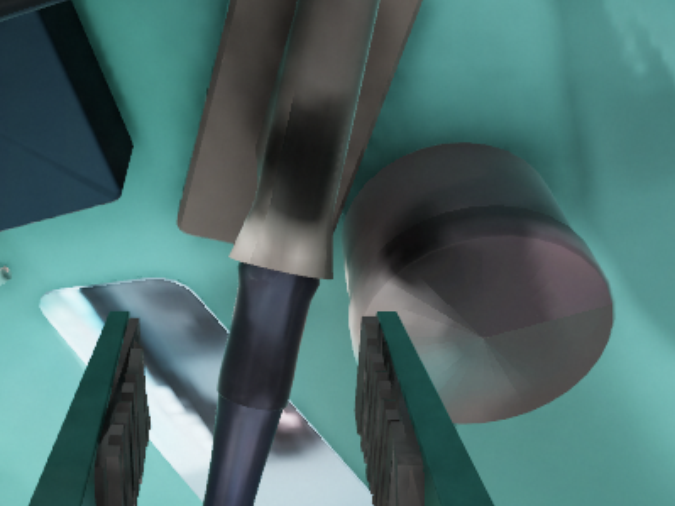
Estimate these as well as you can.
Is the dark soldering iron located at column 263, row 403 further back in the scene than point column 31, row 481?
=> No
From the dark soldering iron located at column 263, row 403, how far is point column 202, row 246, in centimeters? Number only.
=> 10.6
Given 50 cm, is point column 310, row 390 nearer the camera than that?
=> Yes
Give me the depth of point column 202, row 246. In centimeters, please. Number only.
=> 32.2
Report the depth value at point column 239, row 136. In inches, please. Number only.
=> 11.0
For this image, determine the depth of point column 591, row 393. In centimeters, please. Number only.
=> 39.1
